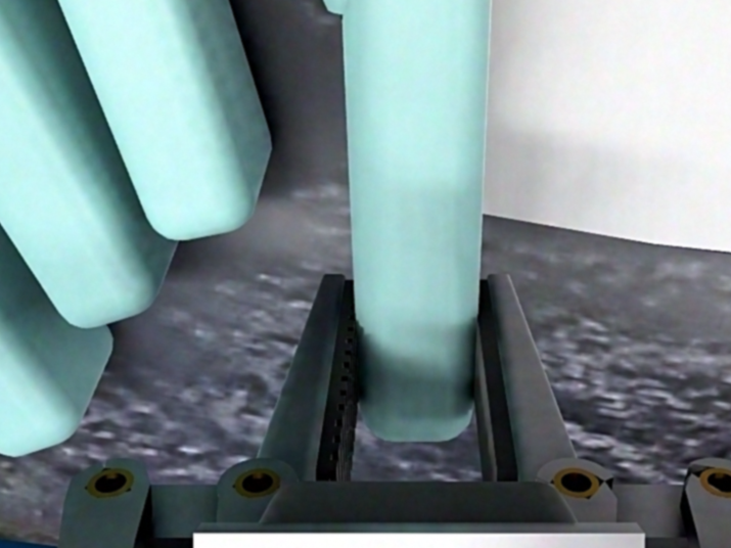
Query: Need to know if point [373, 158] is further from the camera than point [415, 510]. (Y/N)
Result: Y
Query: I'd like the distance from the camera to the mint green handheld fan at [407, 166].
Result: 5.8 inches
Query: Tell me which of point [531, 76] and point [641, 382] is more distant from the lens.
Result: point [641, 382]
